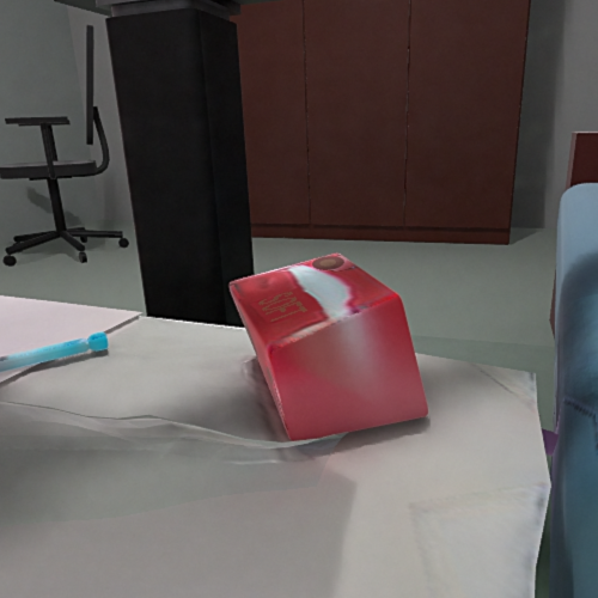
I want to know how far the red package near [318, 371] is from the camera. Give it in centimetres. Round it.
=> 28 centimeters
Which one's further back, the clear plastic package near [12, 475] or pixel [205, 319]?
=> pixel [205, 319]
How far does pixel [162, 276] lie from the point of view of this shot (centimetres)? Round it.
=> 93 centimeters
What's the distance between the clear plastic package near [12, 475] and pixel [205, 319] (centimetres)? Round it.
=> 72 centimeters
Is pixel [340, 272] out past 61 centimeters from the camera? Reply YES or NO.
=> NO
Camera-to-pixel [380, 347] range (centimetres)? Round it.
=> 29 centimeters
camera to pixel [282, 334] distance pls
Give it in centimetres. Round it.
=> 28 centimeters
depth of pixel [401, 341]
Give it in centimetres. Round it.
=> 30 centimeters
